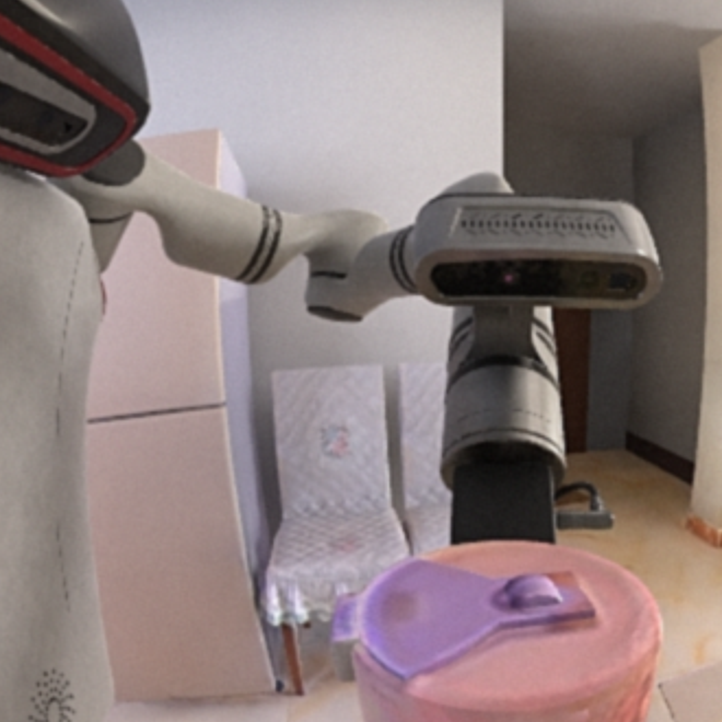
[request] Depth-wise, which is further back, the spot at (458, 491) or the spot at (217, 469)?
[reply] the spot at (217, 469)
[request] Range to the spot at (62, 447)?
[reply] 0.227m
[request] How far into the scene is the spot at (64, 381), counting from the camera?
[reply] 0.236m
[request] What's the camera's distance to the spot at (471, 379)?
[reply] 0.238m
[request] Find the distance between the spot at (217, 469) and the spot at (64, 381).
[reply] 1.228m
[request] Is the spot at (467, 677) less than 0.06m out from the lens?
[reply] no
